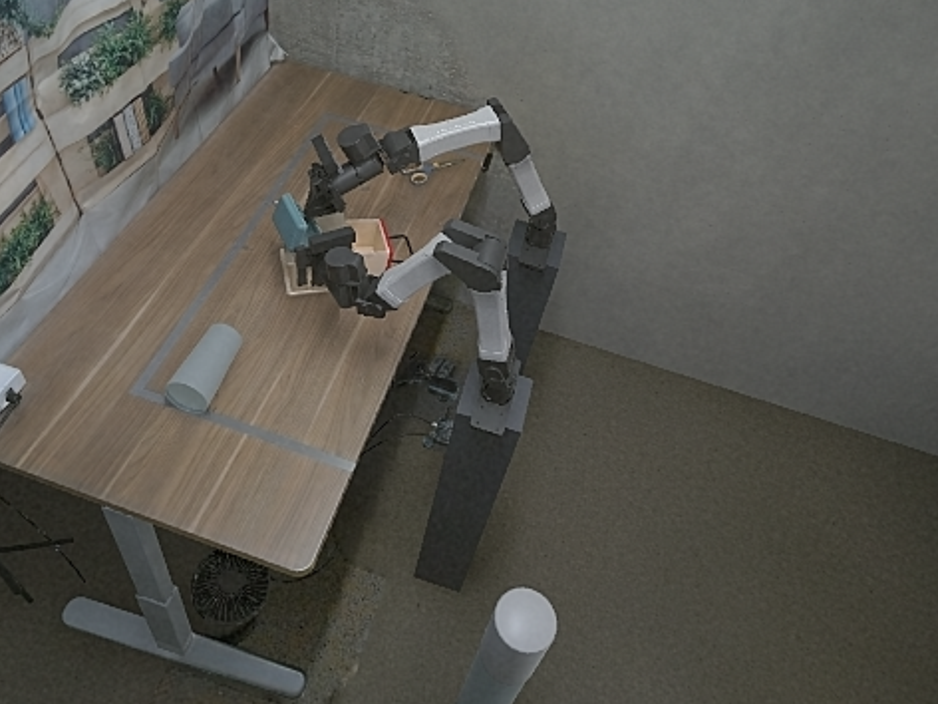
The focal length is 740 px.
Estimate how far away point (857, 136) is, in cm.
200.4
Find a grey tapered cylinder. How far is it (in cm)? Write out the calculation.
Location: (219, 337)
Opposite edges: (178, 407), (236, 330)
Span in pixels = sqrt((236 - 178)**2 + (407 - 330)**2) = 96 px
Actual span ~ 18.5 cm
Depth = focal length * actual span / span in pixels = 740 * 18.5 / 96 = 142.6 cm
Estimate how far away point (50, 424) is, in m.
1.400
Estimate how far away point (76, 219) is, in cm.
160.2
